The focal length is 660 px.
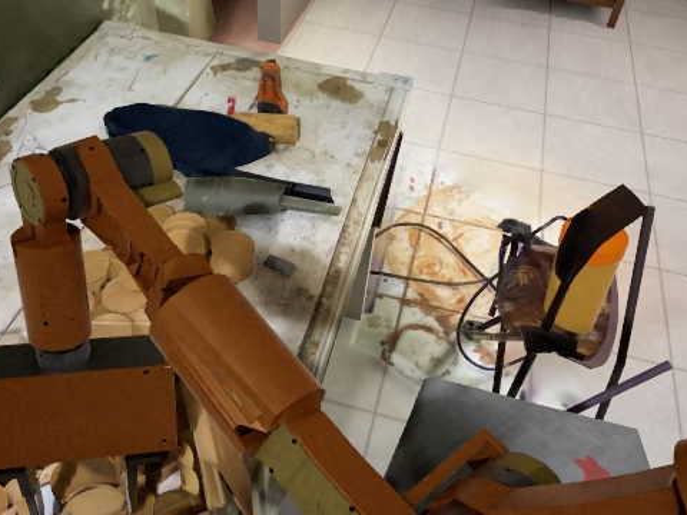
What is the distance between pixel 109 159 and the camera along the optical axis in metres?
0.429

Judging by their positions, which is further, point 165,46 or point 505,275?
point 505,275

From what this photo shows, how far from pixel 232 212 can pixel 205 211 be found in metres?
0.038

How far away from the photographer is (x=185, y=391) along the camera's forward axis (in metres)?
0.593

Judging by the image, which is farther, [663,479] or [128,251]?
[128,251]

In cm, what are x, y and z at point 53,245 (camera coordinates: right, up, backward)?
(-18.8, 0.8, -42.3)

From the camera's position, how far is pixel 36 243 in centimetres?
42.2

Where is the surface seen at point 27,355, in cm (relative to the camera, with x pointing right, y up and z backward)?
(-23.3, -7.2, -48.0)

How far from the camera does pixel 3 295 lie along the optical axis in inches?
30.58

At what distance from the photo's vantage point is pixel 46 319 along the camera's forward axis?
1.449 feet

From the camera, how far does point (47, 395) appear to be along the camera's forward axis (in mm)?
469

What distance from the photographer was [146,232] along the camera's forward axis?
1.346ft

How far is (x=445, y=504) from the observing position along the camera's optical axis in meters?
0.367

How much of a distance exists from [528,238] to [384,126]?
1.565 feet

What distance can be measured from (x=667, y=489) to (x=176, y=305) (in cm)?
26.1

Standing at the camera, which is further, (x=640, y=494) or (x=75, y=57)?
(x=75, y=57)

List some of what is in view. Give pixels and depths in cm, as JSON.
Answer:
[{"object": "curved grey sheet", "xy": [219, 195], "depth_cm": 90.6}, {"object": "wooden block", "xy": [274, 125], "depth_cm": 103.1}, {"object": "chair", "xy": [617, 205], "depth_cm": 103.4}]

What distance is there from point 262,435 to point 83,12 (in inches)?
43.07
